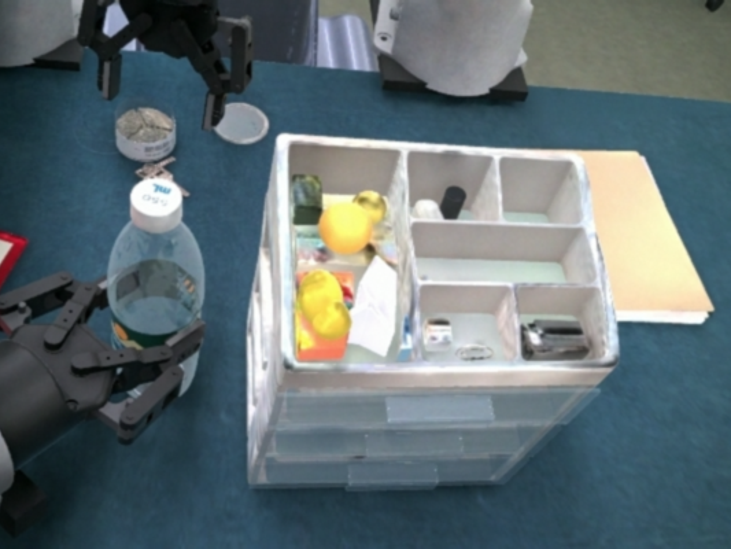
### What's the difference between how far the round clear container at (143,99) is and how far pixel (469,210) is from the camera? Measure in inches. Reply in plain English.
About 9.0 inches.

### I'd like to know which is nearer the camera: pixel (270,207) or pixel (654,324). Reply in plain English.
Pixel (270,207) is closer to the camera.

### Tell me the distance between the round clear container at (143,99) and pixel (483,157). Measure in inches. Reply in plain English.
About 16.5 inches, straight-line.

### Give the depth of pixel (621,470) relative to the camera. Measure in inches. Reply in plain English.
I'd say 28.6 inches.

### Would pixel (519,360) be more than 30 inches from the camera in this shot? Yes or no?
No

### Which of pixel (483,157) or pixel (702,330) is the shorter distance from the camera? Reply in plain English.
Pixel (483,157) is closer to the camera.

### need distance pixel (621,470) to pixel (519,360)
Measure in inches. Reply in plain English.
approx 10.4 inches

